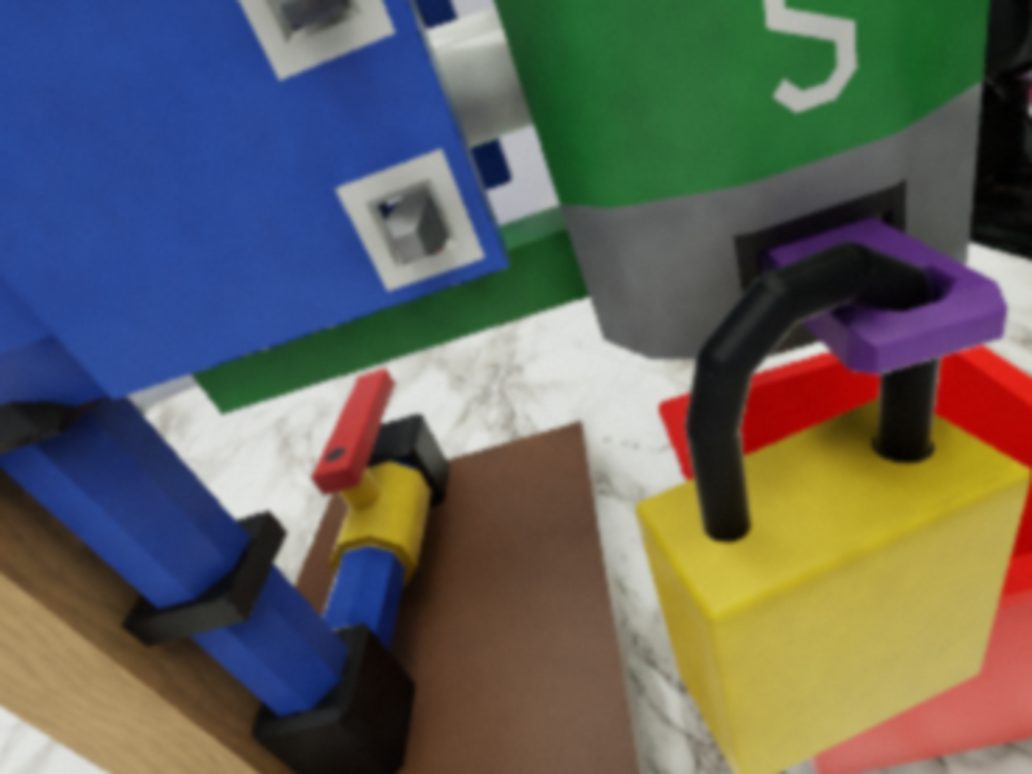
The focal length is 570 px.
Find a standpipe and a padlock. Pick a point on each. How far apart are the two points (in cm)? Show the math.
Standpipe: pixel (110, 239), depth ≈ 7.7 cm
Padlock: pixel (823, 621), depth ≈ 7.0 cm
Difference in the image plane ≈ 10.5 cm
Depth difference = 7.7 − 7.0 = 0.7 cm
Straight-line distance = √(difference in the image plane² + depth difference²) = √(10.5² + 0.7²) = 10.5 cm
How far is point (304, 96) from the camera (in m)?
0.069
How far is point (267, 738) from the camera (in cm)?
17.3
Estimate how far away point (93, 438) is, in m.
0.123
